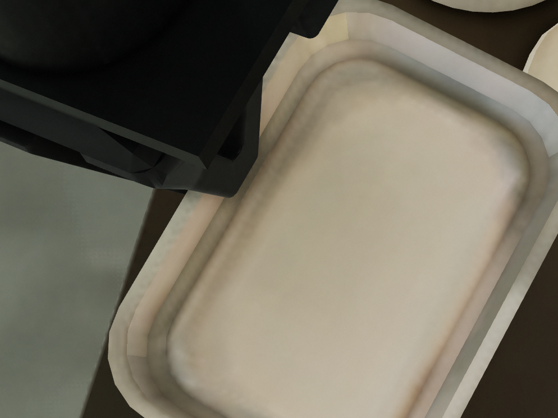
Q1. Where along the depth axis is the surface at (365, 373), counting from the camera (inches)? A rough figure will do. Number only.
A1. 21

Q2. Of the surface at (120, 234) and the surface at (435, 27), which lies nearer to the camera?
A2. surface at (435, 27)

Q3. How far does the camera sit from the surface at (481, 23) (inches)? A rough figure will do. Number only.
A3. 27

